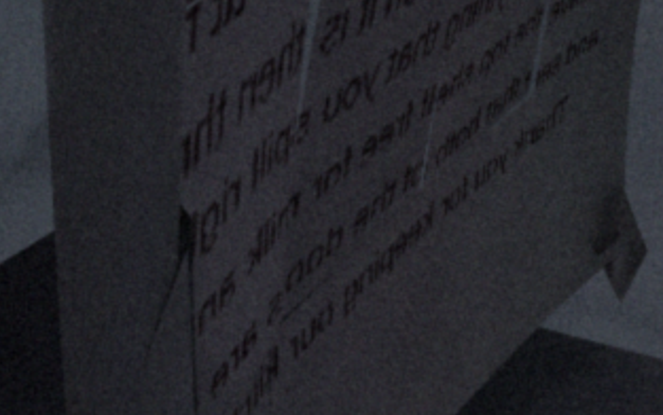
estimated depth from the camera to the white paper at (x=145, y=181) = 2.8 inches
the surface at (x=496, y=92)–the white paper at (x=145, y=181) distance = 7.6 inches
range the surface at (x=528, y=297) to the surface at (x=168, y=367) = 9.0 inches
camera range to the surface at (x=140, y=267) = 2.9 inches
